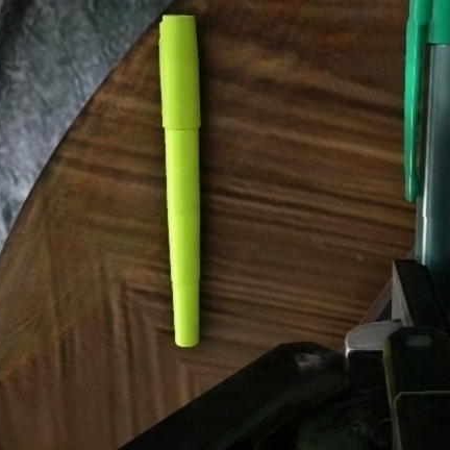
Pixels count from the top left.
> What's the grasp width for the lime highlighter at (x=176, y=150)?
10 mm.
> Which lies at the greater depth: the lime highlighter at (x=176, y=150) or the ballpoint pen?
The lime highlighter.
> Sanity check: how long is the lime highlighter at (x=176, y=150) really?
77 mm.
